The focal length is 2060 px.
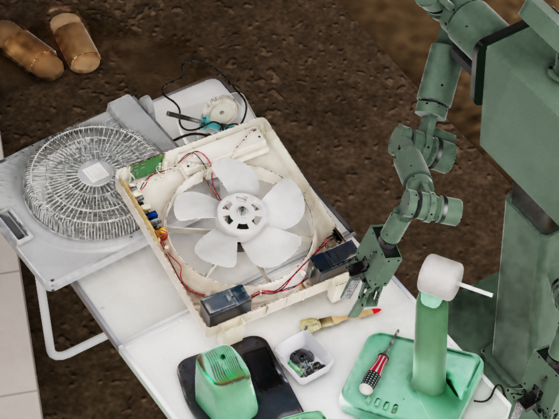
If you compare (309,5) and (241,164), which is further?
(309,5)

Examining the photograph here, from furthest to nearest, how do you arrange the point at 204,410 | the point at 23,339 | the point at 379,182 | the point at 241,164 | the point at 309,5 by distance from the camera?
the point at 309,5 → the point at 379,182 → the point at 23,339 → the point at 241,164 → the point at 204,410

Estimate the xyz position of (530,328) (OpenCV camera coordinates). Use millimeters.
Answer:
(555, 262, 4542)

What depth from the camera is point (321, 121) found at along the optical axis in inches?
227.69

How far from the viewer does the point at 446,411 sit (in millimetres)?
4191

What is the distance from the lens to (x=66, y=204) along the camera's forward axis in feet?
14.807

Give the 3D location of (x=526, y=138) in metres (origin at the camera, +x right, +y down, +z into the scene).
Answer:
(0.500, -0.143, 4.162)

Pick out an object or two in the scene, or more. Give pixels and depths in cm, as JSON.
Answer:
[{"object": "white fan blade", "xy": [265, 248], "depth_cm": 439.0}, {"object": "dark grey rectangular box", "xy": [225, 301], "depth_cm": 429.1}, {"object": "wooden brush", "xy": [324, 322], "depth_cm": 438.9}, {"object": "green fan motor housing", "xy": [217, 376], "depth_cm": 412.2}, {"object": "brown cylinder", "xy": [71, 37], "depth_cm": 594.1}]

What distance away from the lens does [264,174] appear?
4.564 meters

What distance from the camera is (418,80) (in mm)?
5940

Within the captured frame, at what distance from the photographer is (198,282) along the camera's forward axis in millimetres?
4392

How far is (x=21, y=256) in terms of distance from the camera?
14.728 feet

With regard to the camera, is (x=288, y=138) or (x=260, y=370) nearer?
(x=260, y=370)

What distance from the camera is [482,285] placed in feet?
16.206

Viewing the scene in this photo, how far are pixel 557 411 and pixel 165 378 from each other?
0.866 m

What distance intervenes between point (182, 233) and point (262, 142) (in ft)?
0.890

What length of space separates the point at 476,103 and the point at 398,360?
1.841 feet

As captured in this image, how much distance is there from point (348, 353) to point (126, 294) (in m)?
0.506
